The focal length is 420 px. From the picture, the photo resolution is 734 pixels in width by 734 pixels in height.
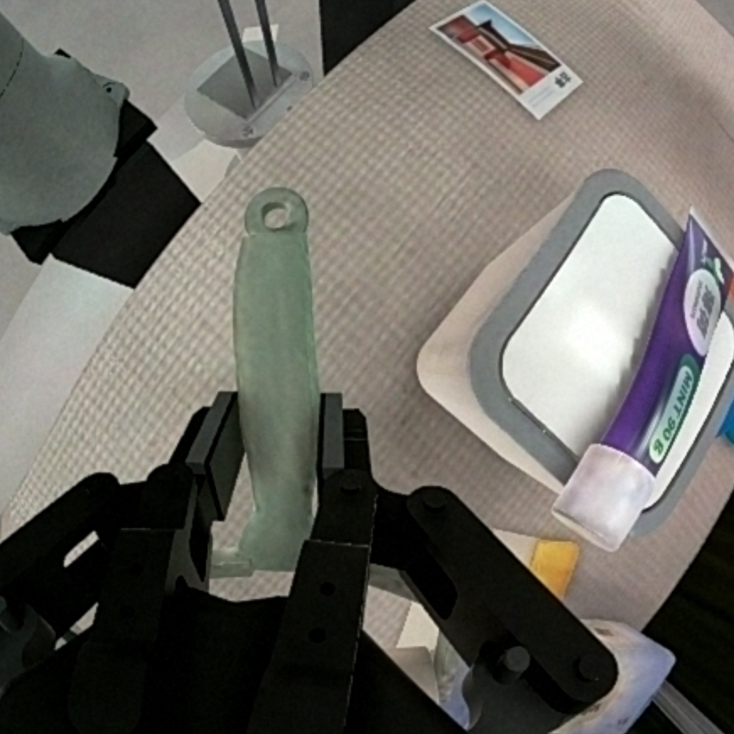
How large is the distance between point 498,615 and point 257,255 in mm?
116

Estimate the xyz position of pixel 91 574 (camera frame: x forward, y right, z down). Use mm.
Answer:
(81, -67, 53)

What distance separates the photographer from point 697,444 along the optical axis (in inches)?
6.51

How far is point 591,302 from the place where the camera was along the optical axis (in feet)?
0.53

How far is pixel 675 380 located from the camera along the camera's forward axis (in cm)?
13.9

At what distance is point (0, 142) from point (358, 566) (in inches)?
13.04

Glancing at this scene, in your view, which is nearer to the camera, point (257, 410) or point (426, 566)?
point (426, 566)

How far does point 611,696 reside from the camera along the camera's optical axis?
25.8cm

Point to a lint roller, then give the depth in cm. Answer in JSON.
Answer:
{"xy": [282, 326], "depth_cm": 12.4}

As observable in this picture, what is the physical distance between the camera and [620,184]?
162mm

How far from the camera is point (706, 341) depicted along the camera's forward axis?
0.15 meters

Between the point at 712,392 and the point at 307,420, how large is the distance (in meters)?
0.20

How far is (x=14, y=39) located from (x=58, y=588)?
1.044 ft

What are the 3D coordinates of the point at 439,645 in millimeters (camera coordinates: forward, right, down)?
(127, 27, 99)

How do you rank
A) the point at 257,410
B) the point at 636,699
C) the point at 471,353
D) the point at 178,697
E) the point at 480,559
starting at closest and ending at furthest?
1. the point at 178,697
2. the point at 480,559
3. the point at 257,410
4. the point at 471,353
5. the point at 636,699

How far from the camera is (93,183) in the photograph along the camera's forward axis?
0.29 metres

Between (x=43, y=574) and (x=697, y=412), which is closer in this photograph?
(x=43, y=574)

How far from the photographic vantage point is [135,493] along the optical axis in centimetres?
9.0

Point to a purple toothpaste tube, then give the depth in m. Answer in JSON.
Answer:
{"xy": [696, 301], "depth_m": 0.148}
